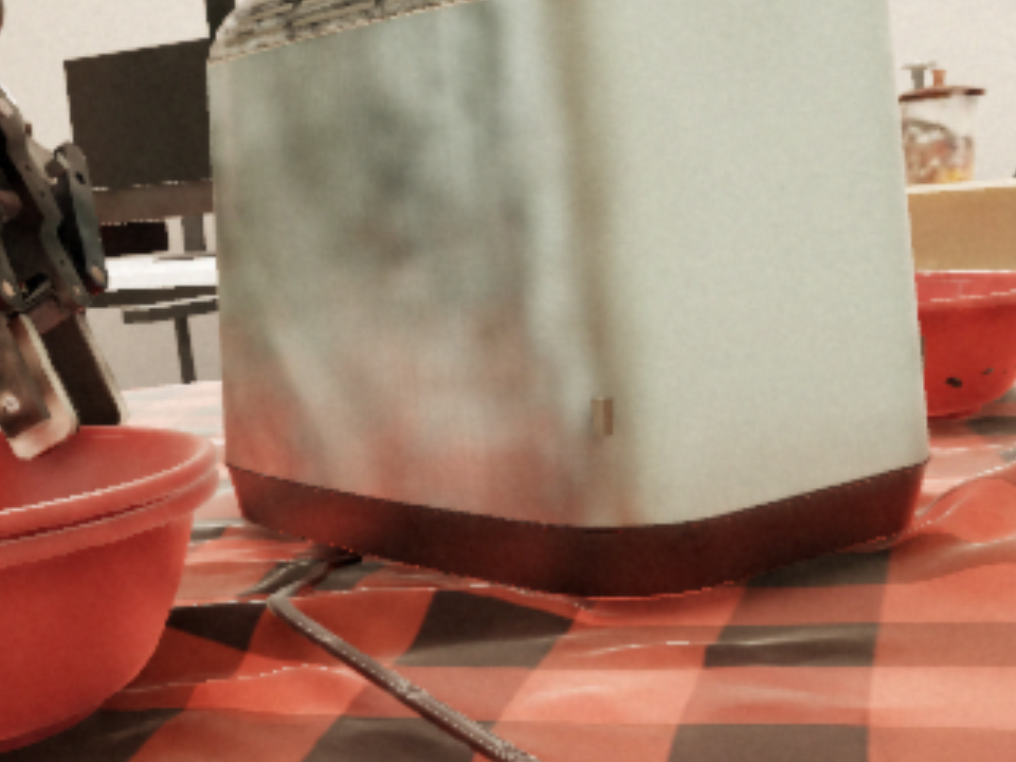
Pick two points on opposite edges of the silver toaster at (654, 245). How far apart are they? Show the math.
True size ≈ 22.8 cm
Endpoints: (216, 264), (911, 235)
Size in the image = √((911 - 216)² + (264 - 235)²) = 696 px
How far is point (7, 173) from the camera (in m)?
0.47
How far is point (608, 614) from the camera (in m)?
0.44
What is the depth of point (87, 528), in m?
0.33
